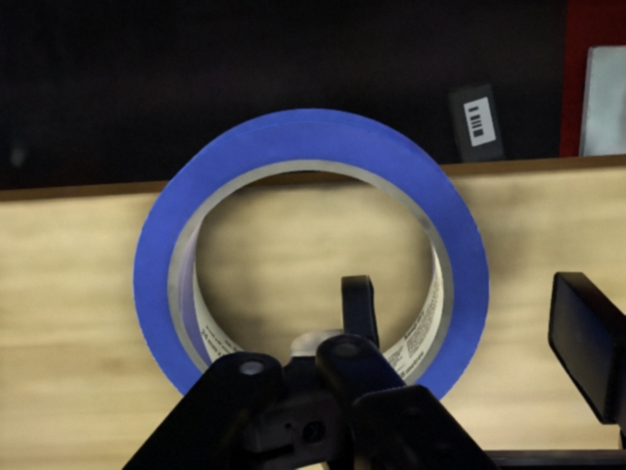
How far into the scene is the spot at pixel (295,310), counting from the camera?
About 20.6 centimetres
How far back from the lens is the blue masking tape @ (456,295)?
About 17.5 centimetres
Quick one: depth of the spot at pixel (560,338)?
About 15.9 centimetres
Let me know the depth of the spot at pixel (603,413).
About 13.5 centimetres
